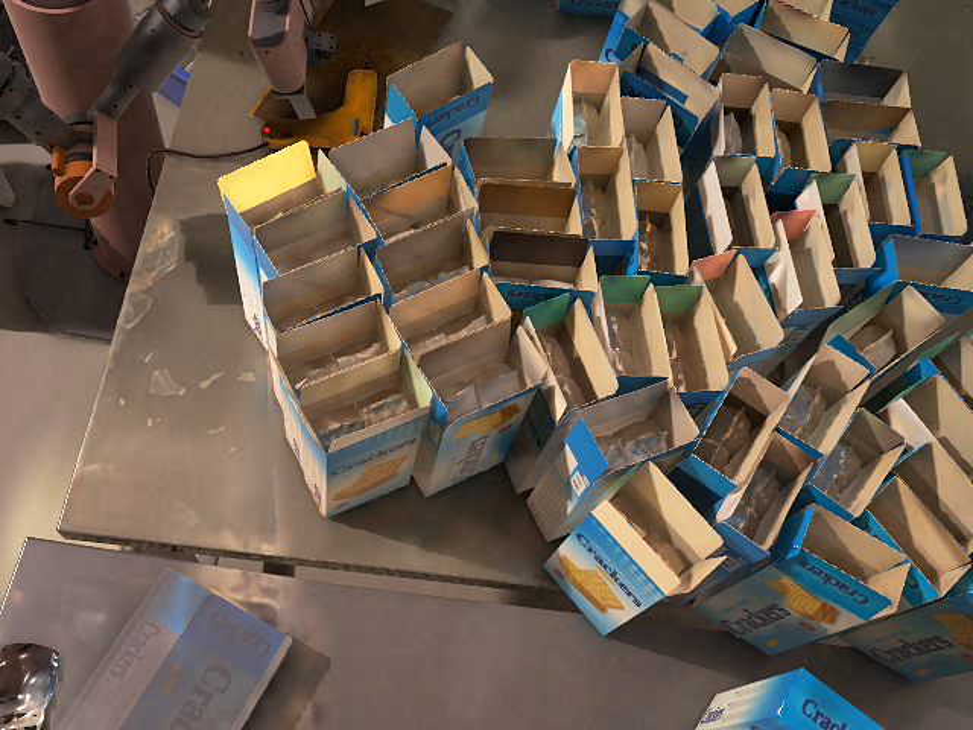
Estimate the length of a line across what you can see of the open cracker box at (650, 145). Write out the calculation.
Physical size ≈ 10.4 cm
Opposite edges: (650, 99), (650, 182)
Apparent size = 182 - 99 = 83 px
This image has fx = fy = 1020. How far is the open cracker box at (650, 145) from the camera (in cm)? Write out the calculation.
Depth = focal length × physical size / apparent size = 1020 × 10.4 / 83 = 127.8 cm
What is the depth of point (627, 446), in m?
1.078
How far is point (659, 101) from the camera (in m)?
1.194
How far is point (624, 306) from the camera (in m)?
1.147
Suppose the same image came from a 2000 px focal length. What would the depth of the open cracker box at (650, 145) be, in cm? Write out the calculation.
Depth = focal length × physical size / apparent size = 2000 × 10.4 / 83 = 250.6 cm
